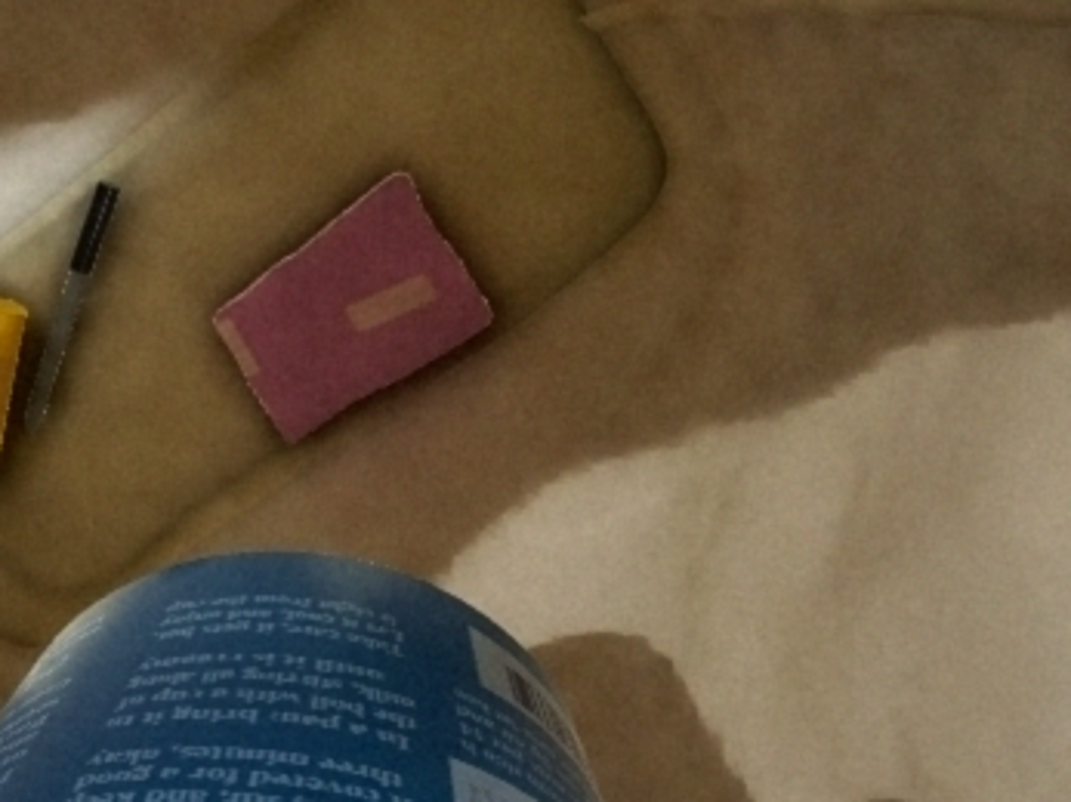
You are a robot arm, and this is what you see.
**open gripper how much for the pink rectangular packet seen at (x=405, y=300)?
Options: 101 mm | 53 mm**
53 mm

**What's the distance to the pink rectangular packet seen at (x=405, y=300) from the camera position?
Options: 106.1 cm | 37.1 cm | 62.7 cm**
37.1 cm

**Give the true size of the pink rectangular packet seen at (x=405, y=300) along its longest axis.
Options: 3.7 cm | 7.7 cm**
7.7 cm

